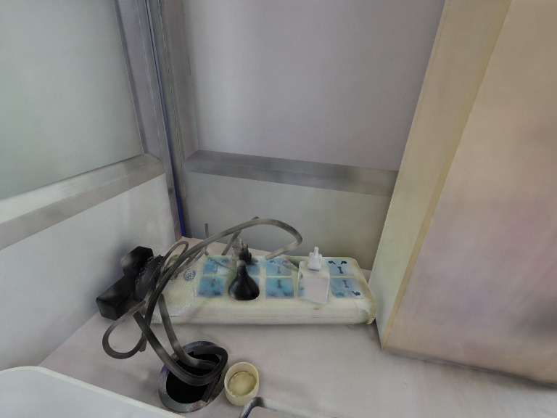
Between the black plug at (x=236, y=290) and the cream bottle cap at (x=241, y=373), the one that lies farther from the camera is the black plug.
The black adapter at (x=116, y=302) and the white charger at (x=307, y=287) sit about 21.2 cm from each other.
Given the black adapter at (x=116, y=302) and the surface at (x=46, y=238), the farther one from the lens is the black adapter at (x=116, y=302).
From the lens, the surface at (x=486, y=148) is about 16.6 cm away.
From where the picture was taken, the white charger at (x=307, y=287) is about 27.3 cm away.
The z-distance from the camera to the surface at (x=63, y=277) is 24.9 cm.
